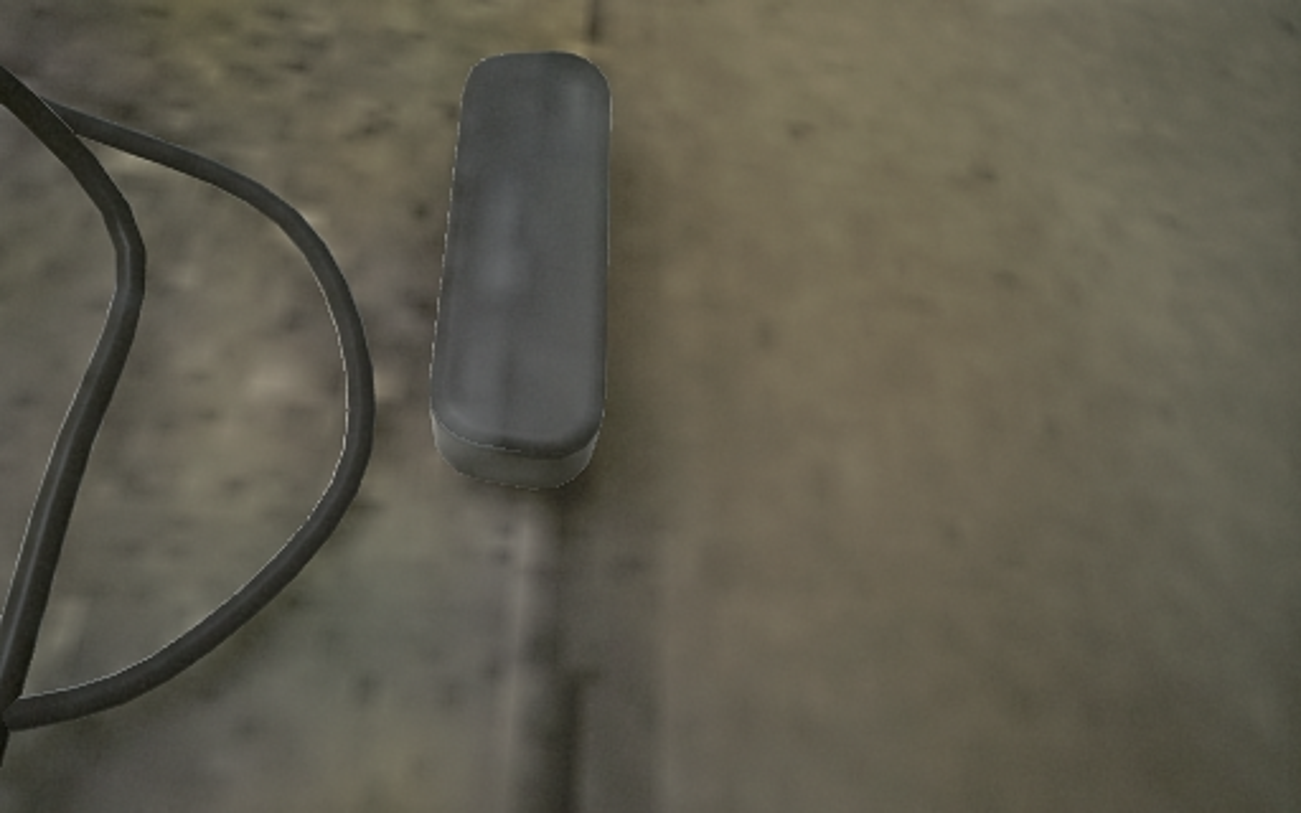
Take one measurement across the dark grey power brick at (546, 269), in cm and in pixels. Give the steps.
Physical size ≈ 3.5 cm
Endpoints: (442, 268), (607, 271)
Apparent size = √((607 - 442)² + (271 - 268)²) = 165 px
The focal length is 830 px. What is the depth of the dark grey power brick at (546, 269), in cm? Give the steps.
Depth = focal length × physical size / apparent size = 830 × 3.5 / 165 = 17.6 cm
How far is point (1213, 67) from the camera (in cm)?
28.8
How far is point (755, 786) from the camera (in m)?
0.166
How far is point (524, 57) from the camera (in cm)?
19.9
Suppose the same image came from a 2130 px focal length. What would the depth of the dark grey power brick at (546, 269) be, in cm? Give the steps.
Depth = focal length × physical size / apparent size = 2130 × 3.5 / 165 = 45.2 cm
